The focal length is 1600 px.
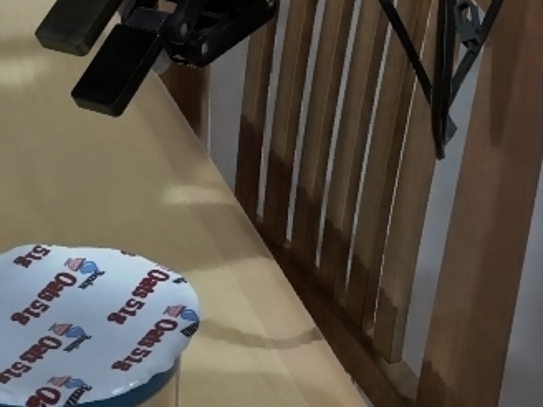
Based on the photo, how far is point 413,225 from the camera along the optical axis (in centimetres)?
100.9

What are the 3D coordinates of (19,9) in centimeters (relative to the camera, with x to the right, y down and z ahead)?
(-16.3, -12.5, 102.8)

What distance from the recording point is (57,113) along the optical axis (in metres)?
0.887

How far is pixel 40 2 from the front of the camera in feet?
3.402

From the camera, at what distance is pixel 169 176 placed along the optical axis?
81.6 cm

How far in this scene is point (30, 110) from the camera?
892 millimetres

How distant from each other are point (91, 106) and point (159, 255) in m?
0.159

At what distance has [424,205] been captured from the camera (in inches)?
39.57

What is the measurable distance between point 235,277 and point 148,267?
0.508 ft

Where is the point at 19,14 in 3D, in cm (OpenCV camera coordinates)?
(-16.2, -12.1, 102.0)

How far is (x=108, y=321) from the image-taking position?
0.550 meters

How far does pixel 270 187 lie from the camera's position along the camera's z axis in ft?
3.910

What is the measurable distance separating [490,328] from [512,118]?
0.134 m

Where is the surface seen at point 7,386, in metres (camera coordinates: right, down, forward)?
(-0.084, 0.059, 0.513)

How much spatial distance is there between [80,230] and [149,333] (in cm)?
23.7

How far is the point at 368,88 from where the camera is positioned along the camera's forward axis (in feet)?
3.474
